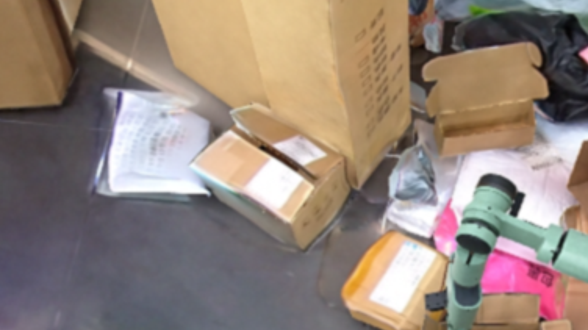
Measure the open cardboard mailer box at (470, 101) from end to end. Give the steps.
Physical size ≈ 23.4 cm
Edges: (425, 108), (548, 90)
Size in the image = √((548 - 425)² + (108 - 90)²) = 124 px
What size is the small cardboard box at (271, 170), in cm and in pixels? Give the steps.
Physical size ≈ 28.2 cm
Edges: (219, 134), (340, 218)
Size in the image = √((340 - 219)² + (218 - 134)²) = 147 px
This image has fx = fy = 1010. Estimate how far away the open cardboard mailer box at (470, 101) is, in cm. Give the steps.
Distance from the camera = focal length · physical size / size in the image = 1010 · 23.4 / 124 = 190.6 cm
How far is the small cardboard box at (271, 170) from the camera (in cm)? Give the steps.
Distance from the camera = focal length · physical size / size in the image = 1010 · 28.2 / 147 = 193.8 cm
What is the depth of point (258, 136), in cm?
187.6
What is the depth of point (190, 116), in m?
2.068
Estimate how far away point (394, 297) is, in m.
1.758
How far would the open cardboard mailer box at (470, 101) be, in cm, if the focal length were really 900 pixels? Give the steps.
Distance from the camera = focal length · physical size / size in the image = 900 · 23.4 / 124 = 169.8 cm
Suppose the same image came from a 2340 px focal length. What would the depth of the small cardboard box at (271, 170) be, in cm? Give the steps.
Distance from the camera = focal length · physical size / size in the image = 2340 · 28.2 / 147 = 448.9 cm
